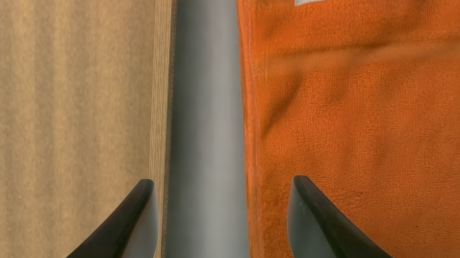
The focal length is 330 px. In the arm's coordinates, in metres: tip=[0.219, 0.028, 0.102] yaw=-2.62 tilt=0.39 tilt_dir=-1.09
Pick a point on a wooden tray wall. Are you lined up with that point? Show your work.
Wooden tray wall: at (166, 31)
Where the gripper would land: (216, 155)
Offset right in the picture ≈ -0.026 m
Offset up in the picture ≈ 0.068 m
Picture right, in the arm's axes = (cos(yaw), sin(yaw)) = (cos(-2.62), sin(-2.62)) = (-0.867, -0.498)
Picture up, in the arm's axes = (-sin(yaw), cos(yaw)) = (0.498, -0.867)
Move = offset right * picture right + offset up * picture up = -0.026 * (-0.867, -0.498) + 0.068 * (0.498, -0.867) = (0.056, -0.046) m
Target = tip + move = (0.219, 0.028) + (0.056, -0.046) = (0.275, -0.018) m
Length of the move = sqrt(0.056^2 + (-0.046)^2) = 0.072 m
Lined up (within 0.02 m)? 0.072 >= 0.02, so no
